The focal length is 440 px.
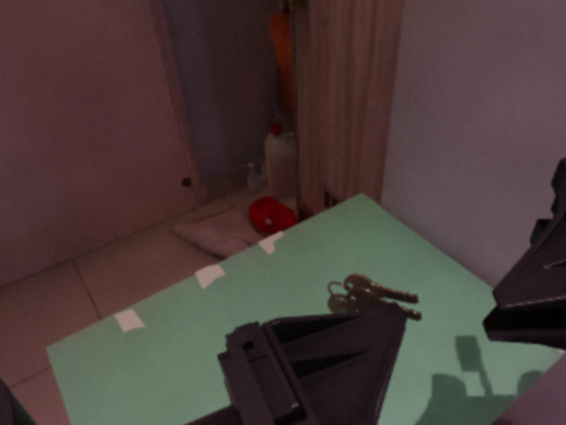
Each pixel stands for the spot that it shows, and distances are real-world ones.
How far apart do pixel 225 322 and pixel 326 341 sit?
1.738 ft

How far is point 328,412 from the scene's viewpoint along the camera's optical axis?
0.188m

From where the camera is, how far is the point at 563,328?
22.1 cm

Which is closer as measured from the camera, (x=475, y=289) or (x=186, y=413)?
(x=186, y=413)

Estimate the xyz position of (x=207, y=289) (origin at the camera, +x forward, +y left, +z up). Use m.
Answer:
(0.783, 0.130, -0.135)

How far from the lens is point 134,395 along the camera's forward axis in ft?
2.083

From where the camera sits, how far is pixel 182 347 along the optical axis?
27.24 inches

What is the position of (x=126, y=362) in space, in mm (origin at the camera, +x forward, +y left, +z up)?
(678, 233, -227)

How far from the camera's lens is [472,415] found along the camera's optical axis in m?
0.573

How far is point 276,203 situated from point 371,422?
1.601 meters

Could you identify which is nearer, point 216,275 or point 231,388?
point 231,388

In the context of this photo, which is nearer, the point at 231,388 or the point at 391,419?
the point at 231,388

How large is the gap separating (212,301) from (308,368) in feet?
1.906

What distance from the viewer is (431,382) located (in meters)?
0.615

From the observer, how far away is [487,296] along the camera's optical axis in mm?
727

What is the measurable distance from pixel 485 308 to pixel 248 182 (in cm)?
129.0

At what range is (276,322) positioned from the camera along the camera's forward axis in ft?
0.685
